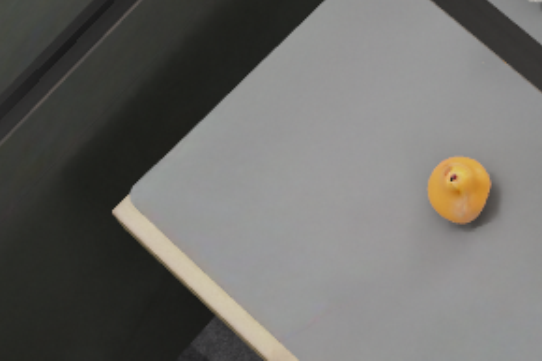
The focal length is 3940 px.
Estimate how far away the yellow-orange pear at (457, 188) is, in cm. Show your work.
Real size: about 7.2 cm
Edge pixels: (444, 216), (473, 159)
Size in pixels = sqrt((473 - 444)^2 + (216 - 159)^2) = 64 px
Distance from the camera = focal length * real size / size in pixels = 3940 * 7.2 / 64 = 443.2 cm
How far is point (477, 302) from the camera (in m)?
4.389
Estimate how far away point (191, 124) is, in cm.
486.5
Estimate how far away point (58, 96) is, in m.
4.545
